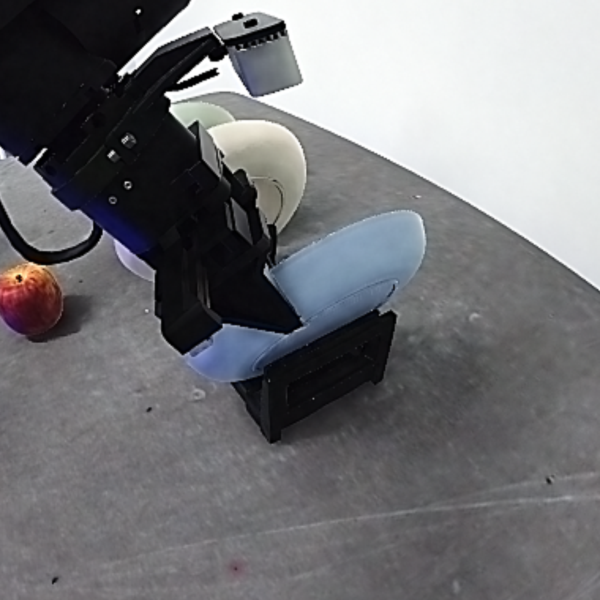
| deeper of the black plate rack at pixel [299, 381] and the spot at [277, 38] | the black plate rack at pixel [299, 381] |
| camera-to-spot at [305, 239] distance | 0.570 metres |
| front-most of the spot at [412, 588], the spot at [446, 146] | the spot at [412, 588] |
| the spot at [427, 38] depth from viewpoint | 0.581 metres |
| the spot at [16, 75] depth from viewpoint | 0.130 metres |
